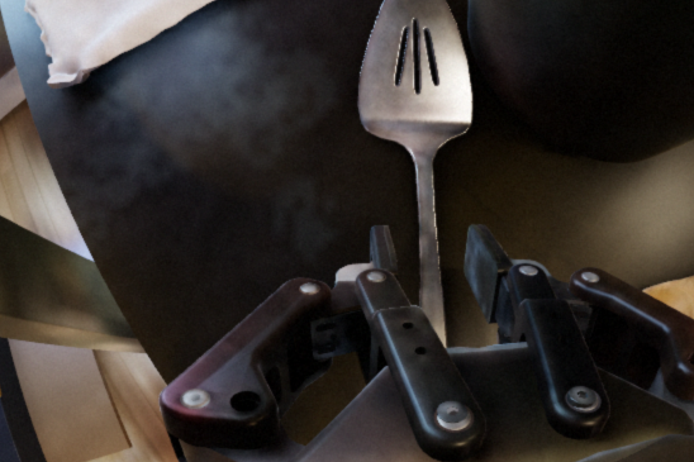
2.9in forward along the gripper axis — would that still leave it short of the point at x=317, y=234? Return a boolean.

False

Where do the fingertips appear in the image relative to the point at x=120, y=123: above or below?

Below

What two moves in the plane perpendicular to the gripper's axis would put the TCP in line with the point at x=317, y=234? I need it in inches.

1.8in left / 0.5in down

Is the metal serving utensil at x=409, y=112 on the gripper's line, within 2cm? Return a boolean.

False

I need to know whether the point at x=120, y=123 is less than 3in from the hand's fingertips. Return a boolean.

False

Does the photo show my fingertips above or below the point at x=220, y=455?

Above

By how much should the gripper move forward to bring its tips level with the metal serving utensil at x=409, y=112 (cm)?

7.8cm

